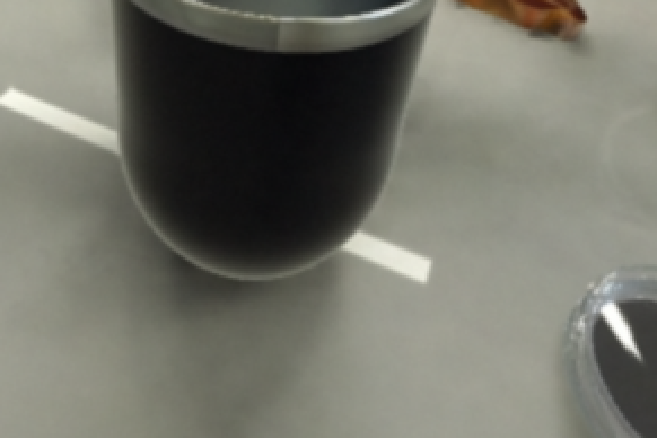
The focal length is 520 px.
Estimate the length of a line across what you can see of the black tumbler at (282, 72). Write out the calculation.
Actual size ≈ 7.2 cm
Edges: (115, 72), (417, 72)
Size in the image = 417 - 115 = 302 px
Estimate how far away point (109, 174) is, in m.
0.215
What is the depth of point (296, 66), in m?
0.104
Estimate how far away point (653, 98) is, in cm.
28.2
